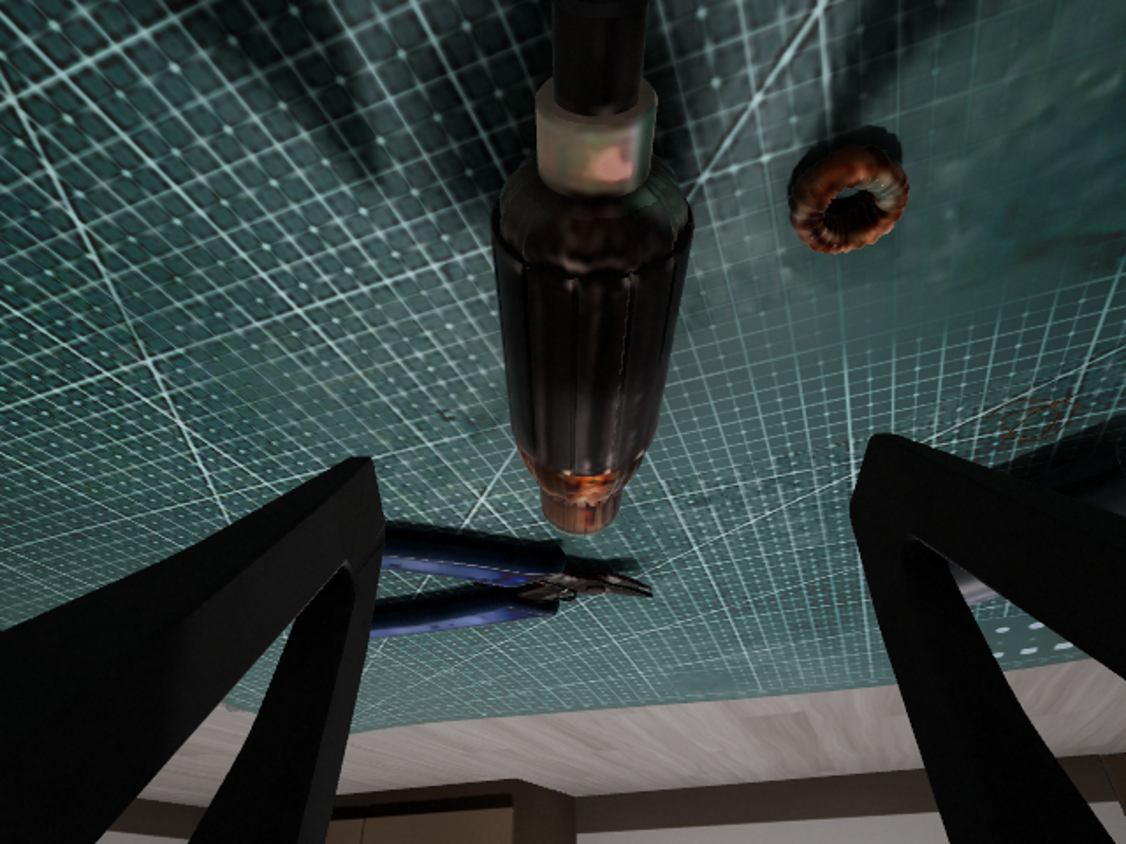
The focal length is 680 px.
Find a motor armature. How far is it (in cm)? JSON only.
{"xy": [593, 319], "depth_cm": 9.4}
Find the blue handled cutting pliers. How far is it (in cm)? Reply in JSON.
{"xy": [398, 551], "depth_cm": 20.0}
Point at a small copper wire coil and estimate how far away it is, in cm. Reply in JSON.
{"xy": [873, 224], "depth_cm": 11.0}
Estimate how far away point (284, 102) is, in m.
0.099
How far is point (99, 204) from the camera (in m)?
0.112
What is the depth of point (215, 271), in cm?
12.4
